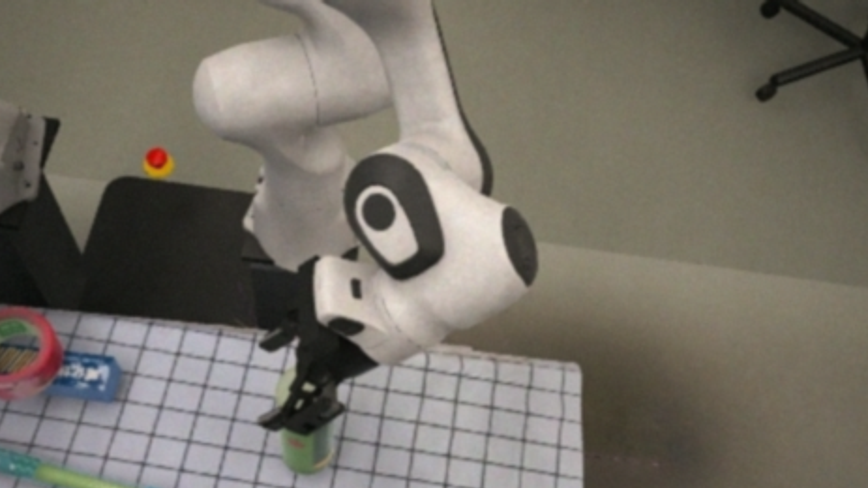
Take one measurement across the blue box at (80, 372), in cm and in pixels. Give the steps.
Actual size ≈ 6.0 cm
Edges: (77, 397), (83, 353)
Size in the image = sqrt((83 - 77)^2 + (397 - 353)^2) = 44 px
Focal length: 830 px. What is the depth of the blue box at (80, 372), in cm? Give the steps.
Distance = focal length * actual size / size in the image = 830 * 6.0 / 44 = 113.2 cm
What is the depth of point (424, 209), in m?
0.698
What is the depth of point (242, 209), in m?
1.941
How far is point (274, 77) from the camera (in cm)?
91.7
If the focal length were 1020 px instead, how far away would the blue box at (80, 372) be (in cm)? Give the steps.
Distance = focal length * actual size / size in the image = 1020 * 6.0 / 44 = 139.1 cm
